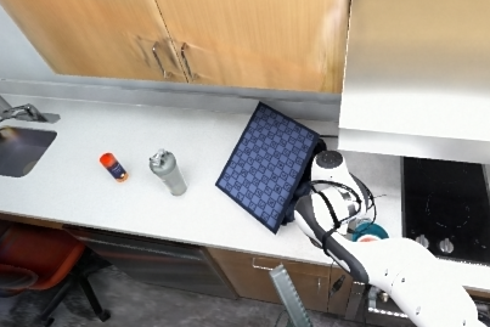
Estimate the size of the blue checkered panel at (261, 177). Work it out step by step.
Physical span ≈ 40.2 cm
Endpoints: (244, 210), (293, 119)
Span in the image = √((293 - 244)² + (210 - 119)²) = 103 px
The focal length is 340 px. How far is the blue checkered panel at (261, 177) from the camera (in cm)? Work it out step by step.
Depth = focal length · physical span / span in the image = 340 · 40.2 / 103 = 132.7 cm
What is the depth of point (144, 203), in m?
1.325
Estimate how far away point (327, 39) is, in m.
0.780
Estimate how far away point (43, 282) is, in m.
1.541
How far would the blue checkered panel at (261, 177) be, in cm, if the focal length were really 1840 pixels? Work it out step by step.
Depth = focal length · physical span / span in the image = 1840 · 40.2 / 103 = 718.1 cm
